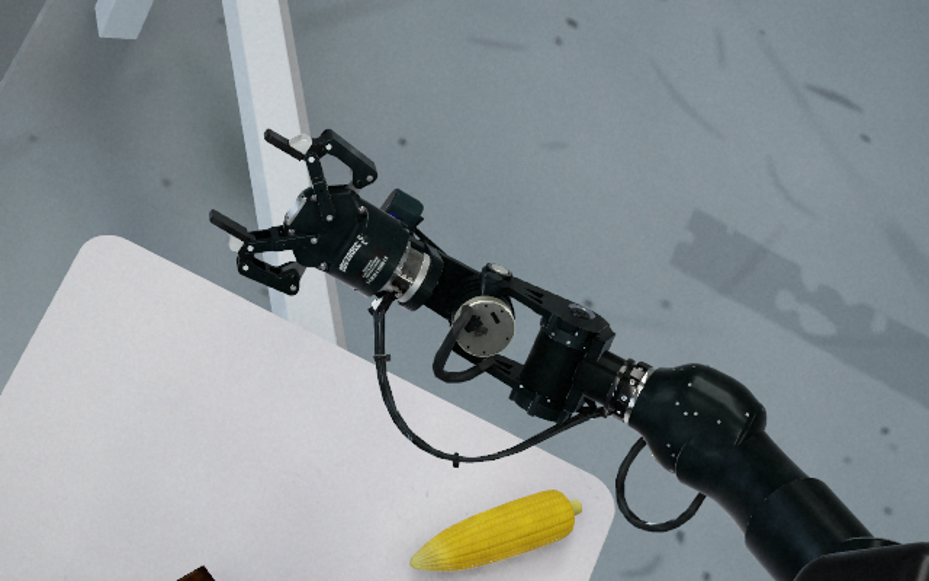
Measured across, the yellow corn comes to 0.05 m.
